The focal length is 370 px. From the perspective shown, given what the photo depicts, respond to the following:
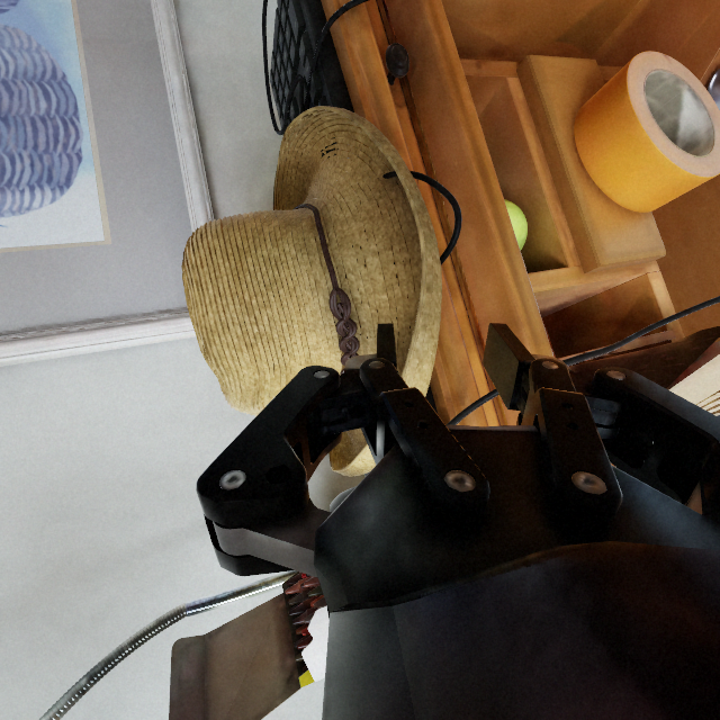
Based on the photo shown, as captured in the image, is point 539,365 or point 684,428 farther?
point 539,365

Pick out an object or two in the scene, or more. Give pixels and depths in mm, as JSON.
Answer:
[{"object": "orange tape roll", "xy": [642, 167], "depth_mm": 294}, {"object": "black desk lamp", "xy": [149, 632], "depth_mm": 298}, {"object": "black power cord", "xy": [680, 314], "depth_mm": 229}]

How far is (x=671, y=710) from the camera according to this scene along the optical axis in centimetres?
2.9

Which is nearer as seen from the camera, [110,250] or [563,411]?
[563,411]

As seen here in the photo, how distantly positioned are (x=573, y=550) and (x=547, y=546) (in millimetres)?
29

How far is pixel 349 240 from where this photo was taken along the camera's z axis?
0.234 metres

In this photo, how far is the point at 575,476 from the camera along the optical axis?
2.95 inches

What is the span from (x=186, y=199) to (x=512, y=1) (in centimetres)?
43.1

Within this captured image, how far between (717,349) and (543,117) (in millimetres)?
247

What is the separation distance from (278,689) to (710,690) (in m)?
0.260

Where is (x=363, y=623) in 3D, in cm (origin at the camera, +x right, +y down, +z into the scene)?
(0.1, 3.6, 5.1)

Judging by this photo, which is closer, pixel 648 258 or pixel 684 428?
pixel 684 428

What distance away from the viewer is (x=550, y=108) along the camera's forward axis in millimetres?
333

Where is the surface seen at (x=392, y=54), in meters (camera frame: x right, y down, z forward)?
(0.023, -0.214, 0.259)

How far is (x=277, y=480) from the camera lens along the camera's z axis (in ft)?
0.282

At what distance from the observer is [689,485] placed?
0.336 feet

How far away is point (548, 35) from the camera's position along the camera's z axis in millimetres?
450

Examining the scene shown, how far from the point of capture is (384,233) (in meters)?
0.231
